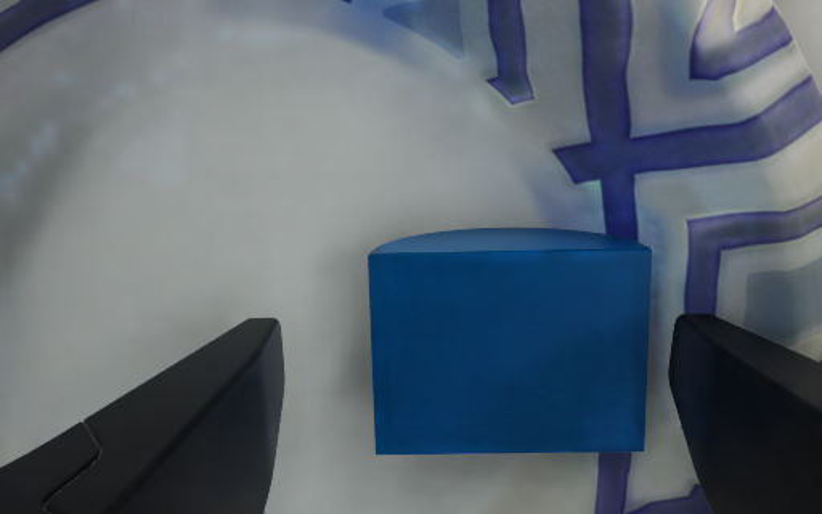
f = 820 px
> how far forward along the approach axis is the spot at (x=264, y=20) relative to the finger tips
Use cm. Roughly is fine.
2 cm
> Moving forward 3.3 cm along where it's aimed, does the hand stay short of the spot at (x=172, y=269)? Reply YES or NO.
NO
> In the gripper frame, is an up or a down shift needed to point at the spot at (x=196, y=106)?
up
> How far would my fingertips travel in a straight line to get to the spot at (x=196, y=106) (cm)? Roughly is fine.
5 cm
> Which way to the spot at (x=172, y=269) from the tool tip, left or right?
left
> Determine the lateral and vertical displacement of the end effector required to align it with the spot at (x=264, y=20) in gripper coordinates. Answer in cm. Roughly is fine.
left 3 cm, then up 4 cm
